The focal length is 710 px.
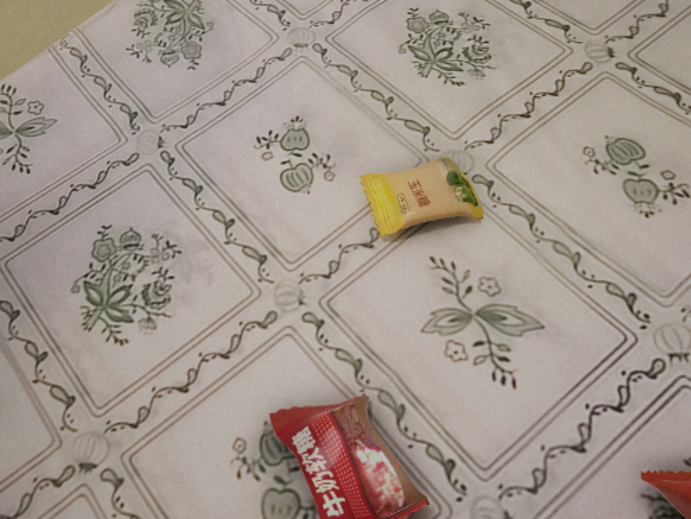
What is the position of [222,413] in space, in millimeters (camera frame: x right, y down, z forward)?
(-43, 53, 248)

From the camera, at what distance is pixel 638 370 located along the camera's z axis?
24.6cm

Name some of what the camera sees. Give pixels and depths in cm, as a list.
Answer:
- yellow wrapped candy [408,204]: 27.3 cm
- red milk candy [323,452]: 22.3 cm

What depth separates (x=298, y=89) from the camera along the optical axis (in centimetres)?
31.5

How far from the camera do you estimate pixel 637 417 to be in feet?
0.78

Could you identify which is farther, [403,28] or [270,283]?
[403,28]

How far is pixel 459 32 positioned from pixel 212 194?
0.443ft

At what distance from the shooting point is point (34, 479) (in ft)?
0.79

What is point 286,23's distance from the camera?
0.33 metres

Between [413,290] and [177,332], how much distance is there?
89 mm

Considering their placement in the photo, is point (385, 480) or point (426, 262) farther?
point (426, 262)

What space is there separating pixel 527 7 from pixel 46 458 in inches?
10.91

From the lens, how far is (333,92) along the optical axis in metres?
0.31

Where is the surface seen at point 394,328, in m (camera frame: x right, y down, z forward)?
(0.017, 0.025, 0.259)

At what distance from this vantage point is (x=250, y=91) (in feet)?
1.04

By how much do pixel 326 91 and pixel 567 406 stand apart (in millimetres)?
163

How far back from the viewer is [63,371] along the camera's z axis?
0.26m
